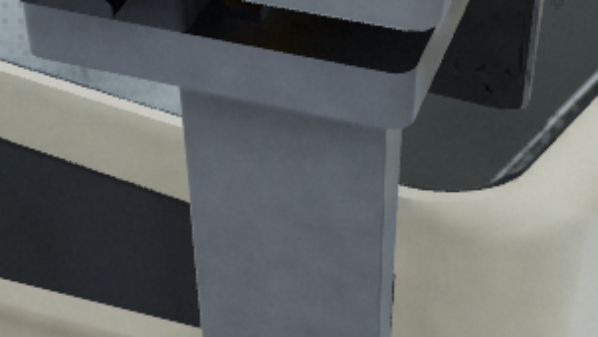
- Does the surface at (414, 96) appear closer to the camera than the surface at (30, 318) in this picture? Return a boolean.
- true
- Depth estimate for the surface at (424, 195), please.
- 285 mm
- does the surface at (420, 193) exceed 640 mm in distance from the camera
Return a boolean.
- false
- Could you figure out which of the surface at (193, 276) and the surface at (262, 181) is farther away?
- the surface at (193, 276)
